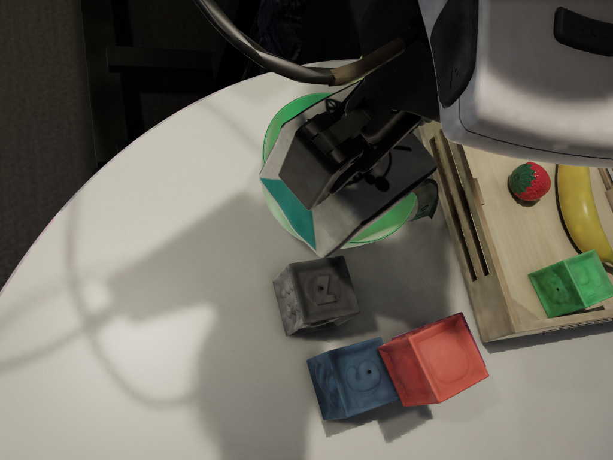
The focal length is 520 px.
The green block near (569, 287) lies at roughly 21.8 inches from the camera.
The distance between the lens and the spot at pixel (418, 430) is 19.2 inches.
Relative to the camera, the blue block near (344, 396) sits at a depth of 16.6 inches.
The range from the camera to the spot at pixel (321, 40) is 65.3 inches.
